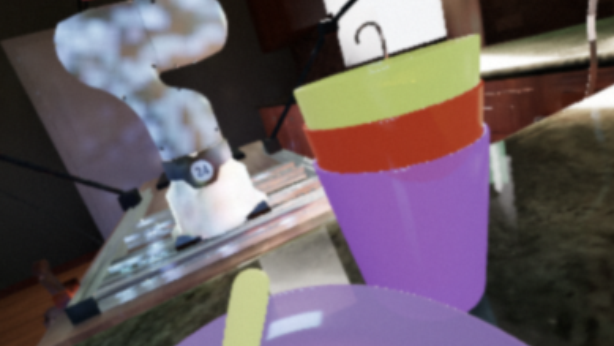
Prompt: Tell me the distance from the viewpoint to point column 146, row 70. Round it. Say it as you would aloud.
Response: Thirty-nine centimetres

Prompt: Say which is nearer to the lens: point column 253, row 209 or the purple cup seen at column 425, row 220.
Response: The purple cup seen at column 425, row 220

Prompt: Does the yellow green cup seen at column 321, row 108 fall at a range of less than 20 centimetres from the camera? (yes/no)
Response: Yes

Prompt: What's the camera depth reading for the red orange cup seen at column 433, row 128? Round it. Say it as you would aloud.
Response: Ten centimetres

Prompt: Work out how far the red orange cup seen at column 433, row 128 is from the yellow green cup seen at column 321, row 108. Round it. Say it as you would aloud.
Response: Four centimetres

